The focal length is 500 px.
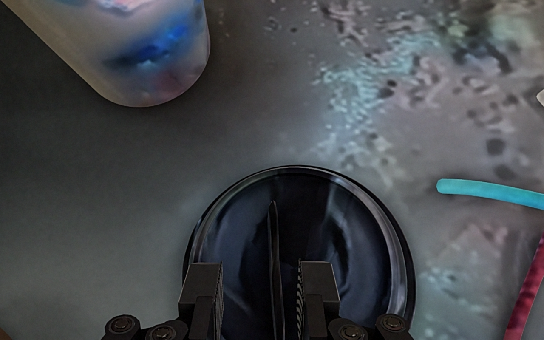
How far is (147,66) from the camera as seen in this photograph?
190mm

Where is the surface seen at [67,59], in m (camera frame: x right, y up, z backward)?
(-0.076, 0.041, -0.187)

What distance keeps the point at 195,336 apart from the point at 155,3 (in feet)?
0.355

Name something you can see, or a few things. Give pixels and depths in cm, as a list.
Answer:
- long red pipe cleaner (538, 259): 18.3 cm
- bent blue pipe cleaner (488, 188): 18.2 cm

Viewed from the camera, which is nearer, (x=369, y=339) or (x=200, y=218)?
(x=369, y=339)

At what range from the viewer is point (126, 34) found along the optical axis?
0.550 ft

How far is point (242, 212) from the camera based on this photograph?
0.609 ft

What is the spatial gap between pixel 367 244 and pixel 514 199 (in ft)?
0.183

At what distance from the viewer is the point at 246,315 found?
172 millimetres

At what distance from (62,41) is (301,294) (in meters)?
0.117

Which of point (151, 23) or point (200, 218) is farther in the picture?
point (200, 218)

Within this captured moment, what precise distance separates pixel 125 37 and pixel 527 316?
17.2cm

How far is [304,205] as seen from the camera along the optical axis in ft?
0.604

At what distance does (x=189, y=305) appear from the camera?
118 millimetres

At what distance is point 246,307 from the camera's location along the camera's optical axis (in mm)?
173

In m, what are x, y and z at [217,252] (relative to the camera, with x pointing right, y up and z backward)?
(-0.020, -0.030, -0.181)

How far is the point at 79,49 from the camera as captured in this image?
0.172 metres

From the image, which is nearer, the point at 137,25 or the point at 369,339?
the point at 369,339
